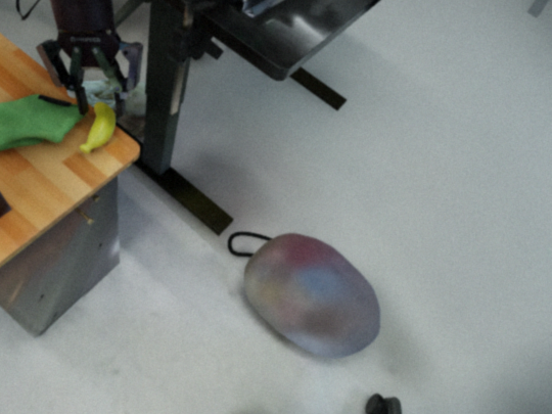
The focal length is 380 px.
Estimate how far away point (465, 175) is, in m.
1.588
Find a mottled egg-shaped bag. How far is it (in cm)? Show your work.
Pixel: (313, 303)
Opposite edges: (244, 232), (366, 346)
Apparent size = √((366 - 244)² + (346 - 232)²) = 167 px
Real size ≈ 46.6 cm
Depth = focal length · real size / apparent size = 380 · 46.6 / 167 = 106.0 cm
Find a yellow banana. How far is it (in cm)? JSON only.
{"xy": [106, 120], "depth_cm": 57.9}
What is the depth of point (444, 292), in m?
1.272
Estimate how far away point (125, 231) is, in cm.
113.5
